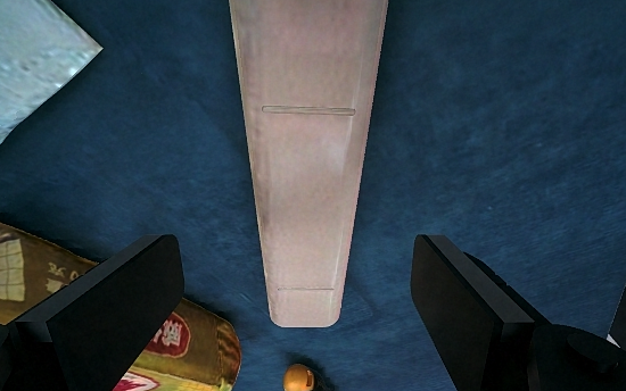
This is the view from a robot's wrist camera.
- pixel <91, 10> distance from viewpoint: 9.3 centimetres.
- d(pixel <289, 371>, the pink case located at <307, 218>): 18.9 centimetres.
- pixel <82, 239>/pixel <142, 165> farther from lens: Pixel <82, 239>.
